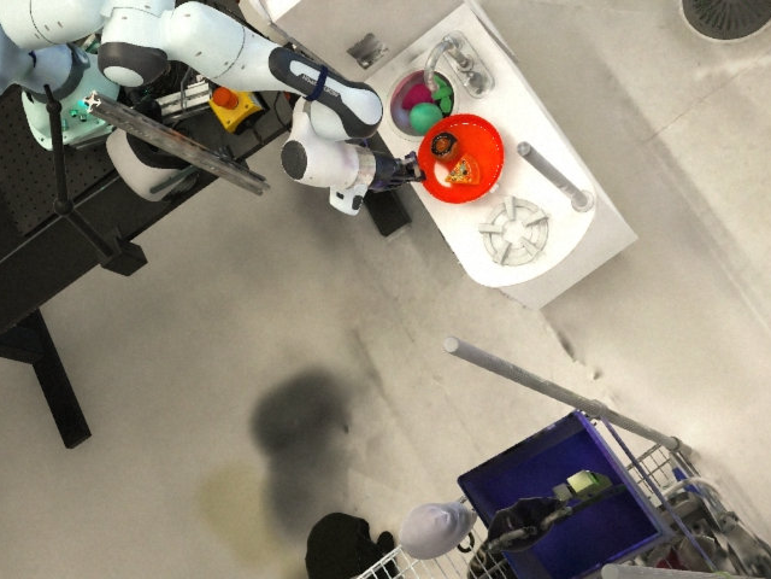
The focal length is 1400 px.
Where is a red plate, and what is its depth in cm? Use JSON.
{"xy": [484, 147], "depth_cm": 276.5}
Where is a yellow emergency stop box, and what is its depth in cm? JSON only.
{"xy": [236, 121], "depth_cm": 267.8}
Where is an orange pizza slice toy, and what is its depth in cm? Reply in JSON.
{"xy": [470, 171], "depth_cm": 274.9}
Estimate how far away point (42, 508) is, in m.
3.618
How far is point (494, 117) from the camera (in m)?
2.805
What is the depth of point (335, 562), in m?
3.166
